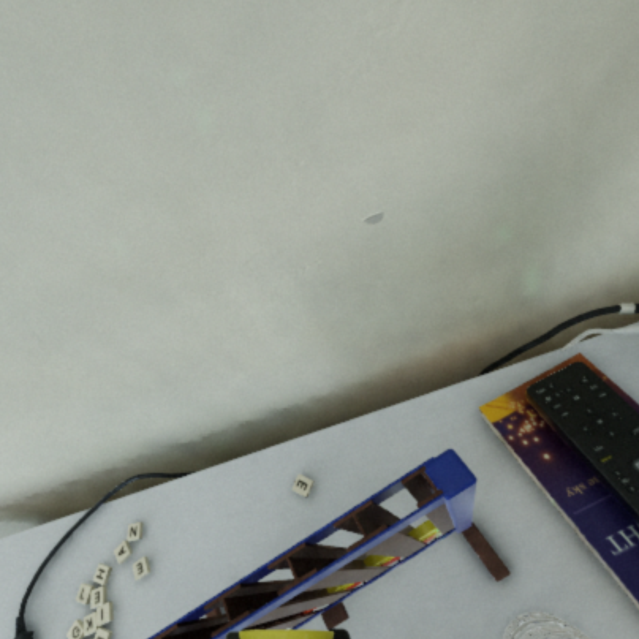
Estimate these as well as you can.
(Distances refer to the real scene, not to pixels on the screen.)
### What is the direct line distance between the spot at pixel [217, 264] and the spot at pixel [495, 179]?
The distance from the spot at pixel [217, 264] to the spot at pixel [495, 179] is 19.9 cm.

### What depth would a depth sensor at the camera report for the spot at pixel [601, 442]?
From the lens, the spot at pixel [601, 442] is about 31.7 cm away.

### What's the z-distance of the spot at pixel [276, 313] from the camera?
Seen from the camera, the spot at pixel [276, 313] lies at a depth of 33.3 cm.

### The spot at pixel [276, 487] or the spot at pixel [622, 438]: which one is nearer the camera?
In this photo, of the spot at pixel [276, 487] and the spot at pixel [622, 438], the one closer to the camera is the spot at pixel [622, 438].

### I need to know if the spot at pixel [495, 179] is closer than 21 cm to the camera. Return a boolean.
False

### How far back from the lens is the spot at pixel [81, 13]?
The distance from the camera to the spot at pixel [81, 13] is 15.1 cm.

### Is the spot at pixel [217, 264] at less than 40 cm from the camera? Return a boolean.
True

